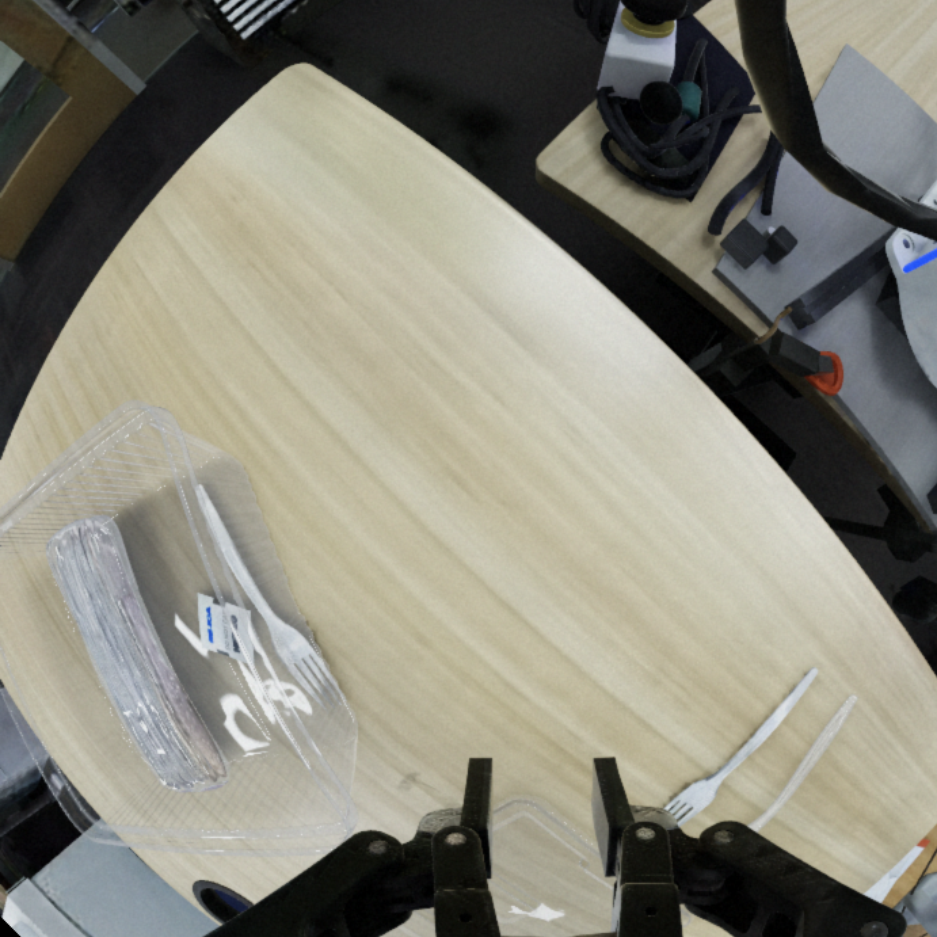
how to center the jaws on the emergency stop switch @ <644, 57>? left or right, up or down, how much 3.4 inches to the right and 16.1 inches up, roughly.
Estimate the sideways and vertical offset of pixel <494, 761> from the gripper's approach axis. The sideways and vertical offset from the gripper's axis to pixel <494, 761> is 0.9 inches to the left and 3.1 inches down.
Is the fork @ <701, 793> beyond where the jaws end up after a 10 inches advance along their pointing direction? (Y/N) N
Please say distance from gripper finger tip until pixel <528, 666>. 4.9 inches.
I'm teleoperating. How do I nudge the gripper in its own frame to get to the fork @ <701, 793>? Using the gripper's own axes, the move from the fingertips to the fork @ <701, 793> is 4.5 inches to the right, 4.6 inches down and 4.9 inches forward.
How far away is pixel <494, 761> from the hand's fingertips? Around 6.0 inches to pixel <494, 761>.
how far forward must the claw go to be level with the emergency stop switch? 4.7 inches.
